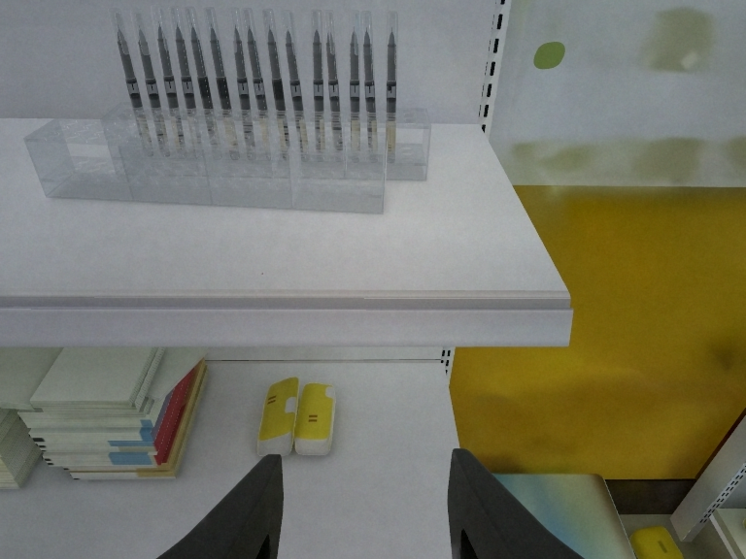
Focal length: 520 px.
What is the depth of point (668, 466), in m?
1.307
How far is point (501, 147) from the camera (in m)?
0.771
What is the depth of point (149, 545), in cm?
64.5
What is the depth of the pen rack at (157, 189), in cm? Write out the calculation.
Actual span: about 31.1 cm
Edges: (31, 157), (386, 173)
Span in pixels = sqrt((386 - 31)^2 + (173 - 157)^2) = 355 px
Distance from the camera = focal length * actual span / span in pixels = 520 * 31.1 / 355 = 45.6 cm
